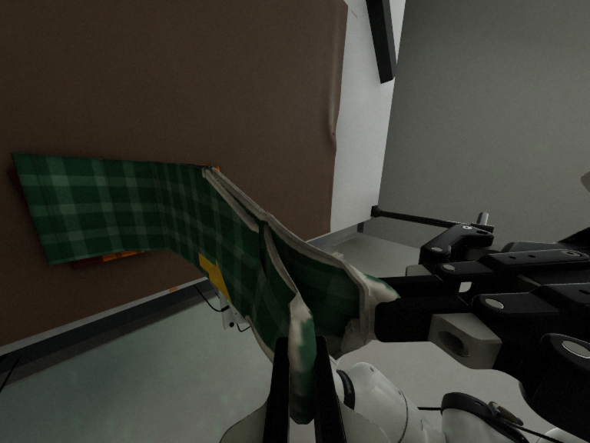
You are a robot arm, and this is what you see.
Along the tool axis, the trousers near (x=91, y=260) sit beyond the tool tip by 7.7 inches.
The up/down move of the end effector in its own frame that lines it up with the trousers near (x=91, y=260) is 2.2 inches down.
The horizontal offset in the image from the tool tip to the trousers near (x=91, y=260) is 13.1 inches to the left.
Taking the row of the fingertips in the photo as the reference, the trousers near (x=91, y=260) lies above it.
